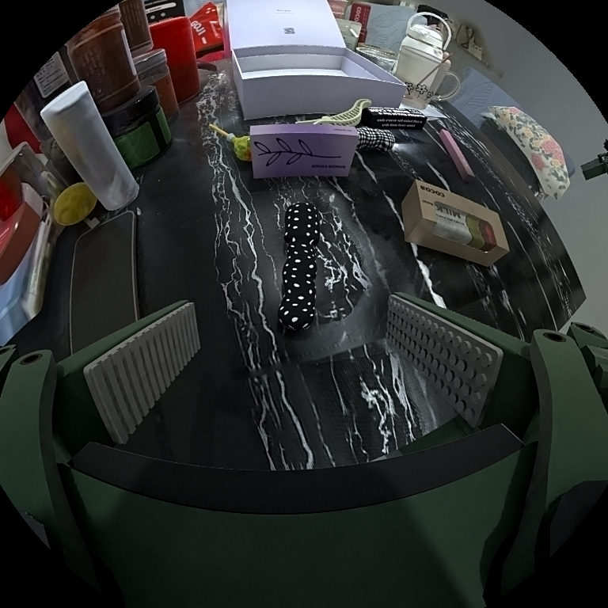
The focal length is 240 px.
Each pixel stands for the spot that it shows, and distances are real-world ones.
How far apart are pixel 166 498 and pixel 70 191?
287mm

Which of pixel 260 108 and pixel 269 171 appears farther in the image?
pixel 260 108

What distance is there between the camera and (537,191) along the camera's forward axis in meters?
0.347

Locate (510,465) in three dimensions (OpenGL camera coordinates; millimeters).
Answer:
(21, -16, -14)

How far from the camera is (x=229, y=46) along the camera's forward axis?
12.97 inches

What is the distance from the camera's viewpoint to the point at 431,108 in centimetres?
31.3

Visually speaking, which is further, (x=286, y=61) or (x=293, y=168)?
(x=286, y=61)

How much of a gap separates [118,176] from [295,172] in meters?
0.171

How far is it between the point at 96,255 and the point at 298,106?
28.9 cm

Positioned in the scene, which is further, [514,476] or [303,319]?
[303,319]

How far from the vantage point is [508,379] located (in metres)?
0.038

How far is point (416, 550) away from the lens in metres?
0.010

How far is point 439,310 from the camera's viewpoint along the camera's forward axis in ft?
0.237

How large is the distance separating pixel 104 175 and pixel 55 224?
9.8 centimetres

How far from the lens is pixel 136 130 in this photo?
0.163 metres

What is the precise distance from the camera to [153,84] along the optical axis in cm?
16.6

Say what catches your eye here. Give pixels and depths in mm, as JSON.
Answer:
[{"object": "reddish brown jar", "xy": [122, 97], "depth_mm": 130}, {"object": "white tube", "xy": [92, 150], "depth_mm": 117}, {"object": "polka dot hair accessory", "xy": [302, 283], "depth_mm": 154}, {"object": "purple cosmetic box", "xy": [275, 153], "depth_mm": 178}, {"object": "beige chocolate box", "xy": [471, 228], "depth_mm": 165}, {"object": "pale blue rectangular case", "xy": [32, 271], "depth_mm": 121}]

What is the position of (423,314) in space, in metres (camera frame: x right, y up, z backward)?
(0.040, -0.004, -0.075)
